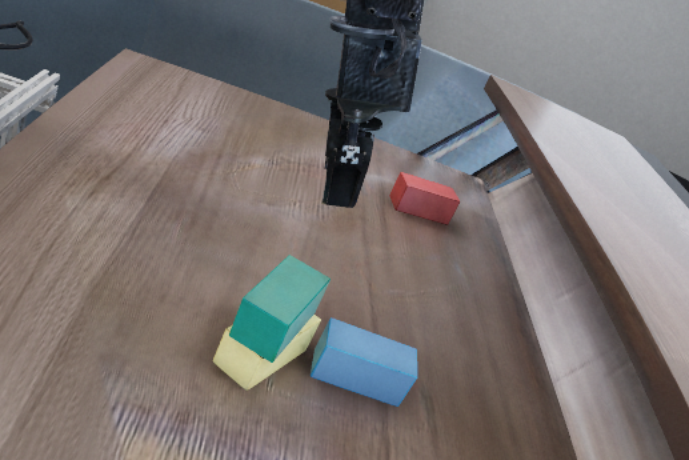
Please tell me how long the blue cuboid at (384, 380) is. close to 6.6 centimetres
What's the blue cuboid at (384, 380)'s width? My estimate is 3.8 centimetres.
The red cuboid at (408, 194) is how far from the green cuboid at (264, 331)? approx 31.7 centimetres
